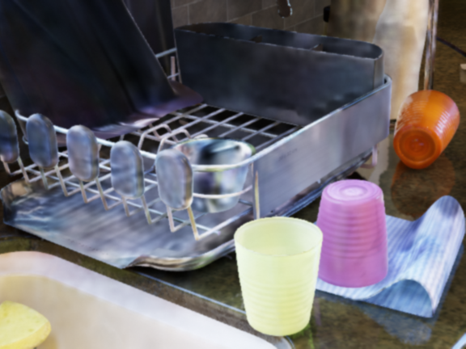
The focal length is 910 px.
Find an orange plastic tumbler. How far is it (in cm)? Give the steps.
Location: (424, 117)
Endpoints: (398, 113), (448, 143)
Apparent size = √((448 − 398)² + (143 − 113)²) = 58 px
Physical size ≈ 7.5 cm
Depth = focal length × physical size / apparent size = 910 × 7.5 / 58 = 117.7 cm
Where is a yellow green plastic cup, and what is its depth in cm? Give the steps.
Location: (278, 249)
Endpoints: (278, 217), (278, 335)
Apparent size = 335 − 217 = 118 px
Physical size ≈ 10.7 cm
Depth = focal length × physical size / apparent size = 910 × 10.7 / 118 = 82.5 cm
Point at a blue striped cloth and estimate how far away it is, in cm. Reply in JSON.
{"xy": [418, 245], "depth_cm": 89.0}
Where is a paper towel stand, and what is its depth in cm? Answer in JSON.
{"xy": [426, 79], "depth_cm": 126.2}
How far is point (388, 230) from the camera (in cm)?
96.6
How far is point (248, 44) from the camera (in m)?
1.15
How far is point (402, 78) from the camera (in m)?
1.25
